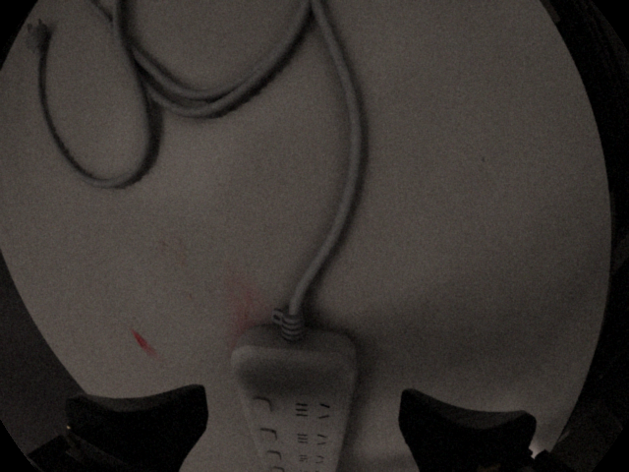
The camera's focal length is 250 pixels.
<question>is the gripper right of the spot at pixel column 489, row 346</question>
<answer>No.</answer>
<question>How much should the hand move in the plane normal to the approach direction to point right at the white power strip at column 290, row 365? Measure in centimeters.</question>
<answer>You'd move 0.6 cm to the left and 2.1 cm up.</answer>
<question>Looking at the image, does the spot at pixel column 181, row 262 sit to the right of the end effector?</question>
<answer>No.</answer>
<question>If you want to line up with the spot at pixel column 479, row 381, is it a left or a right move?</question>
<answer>Right for the spot at pixel column 479, row 381.</answer>
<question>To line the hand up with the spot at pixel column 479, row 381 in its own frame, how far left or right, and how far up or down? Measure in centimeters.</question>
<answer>To line the gripper up with the spot at pixel column 479, row 381 in its own frame, it should move 14.3 cm to the right and 2.7 cm down.</answer>
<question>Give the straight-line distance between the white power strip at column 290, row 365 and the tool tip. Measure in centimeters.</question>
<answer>About 2.6 cm straight-line.</answer>
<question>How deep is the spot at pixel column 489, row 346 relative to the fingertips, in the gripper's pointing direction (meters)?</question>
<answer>About 0.037 m, forward only.</answer>
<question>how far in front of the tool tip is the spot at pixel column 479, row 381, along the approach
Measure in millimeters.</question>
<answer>52 mm or so.</answer>
